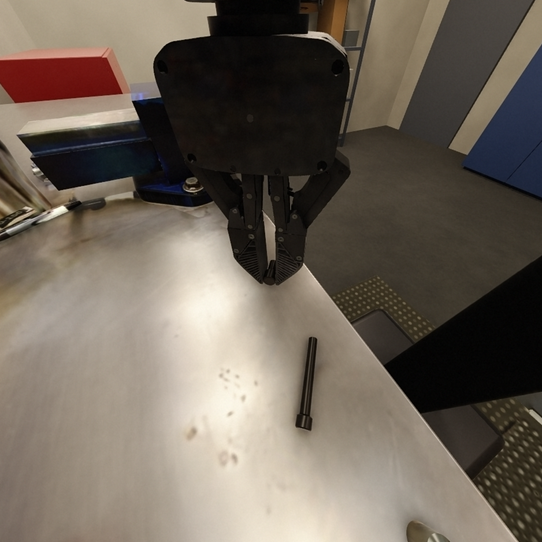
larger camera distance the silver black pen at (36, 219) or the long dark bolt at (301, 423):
the silver black pen
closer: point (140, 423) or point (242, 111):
point (242, 111)
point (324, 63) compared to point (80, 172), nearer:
point (324, 63)
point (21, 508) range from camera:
0.133 metres
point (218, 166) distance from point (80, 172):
0.325 metres
